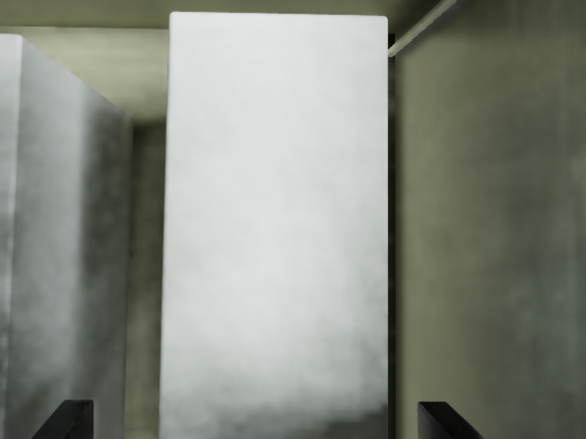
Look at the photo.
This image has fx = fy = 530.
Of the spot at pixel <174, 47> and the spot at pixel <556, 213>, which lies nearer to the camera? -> spot at pixel <174, 47>
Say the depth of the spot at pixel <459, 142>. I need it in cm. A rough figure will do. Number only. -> 23
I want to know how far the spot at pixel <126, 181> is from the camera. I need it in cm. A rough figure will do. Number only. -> 29
